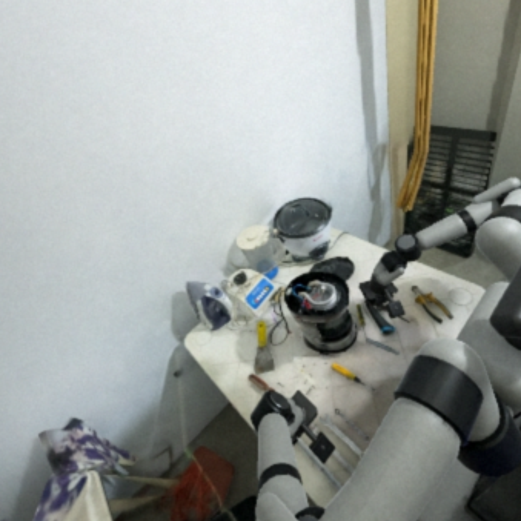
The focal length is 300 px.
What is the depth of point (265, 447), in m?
0.47
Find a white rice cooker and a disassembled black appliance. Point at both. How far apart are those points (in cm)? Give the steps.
White rice cooker: at (298, 246), depth ~ 123.3 cm
Disassembled black appliance: at (332, 335), depth ~ 95.4 cm
Offset in the image plane ~ 28.6 cm
Depth offset = 123.3 - 95.4 = 27.9 cm
Distance = sqrt(offset in the image plane**2 + depth offset**2) = sqrt(28.6**2 + 27.9**2) = 40.0 cm
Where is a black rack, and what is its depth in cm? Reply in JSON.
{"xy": [424, 212], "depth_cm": 209.4}
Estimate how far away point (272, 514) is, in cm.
33.7
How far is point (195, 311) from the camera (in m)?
1.13
